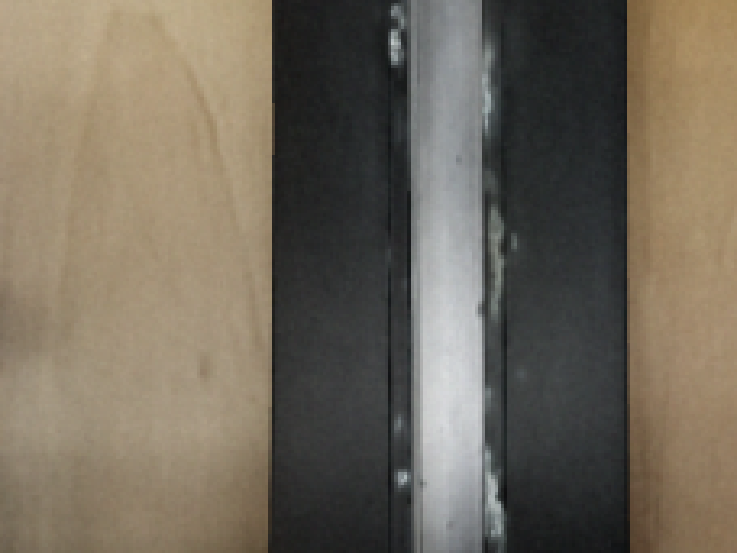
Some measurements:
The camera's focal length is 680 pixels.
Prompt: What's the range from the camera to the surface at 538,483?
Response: Roughly 12.0 centimeters.

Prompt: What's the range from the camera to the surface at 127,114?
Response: Roughly 16.9 centimeters.

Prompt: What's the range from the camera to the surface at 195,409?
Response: Roughly 15.9 centimeters.

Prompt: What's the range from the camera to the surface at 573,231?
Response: Roughly 12.4 centimeters.

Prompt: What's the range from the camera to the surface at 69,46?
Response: Roughly 17.3 centimeters.

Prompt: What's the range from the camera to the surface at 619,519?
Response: Roughly 11.6 centimeters.

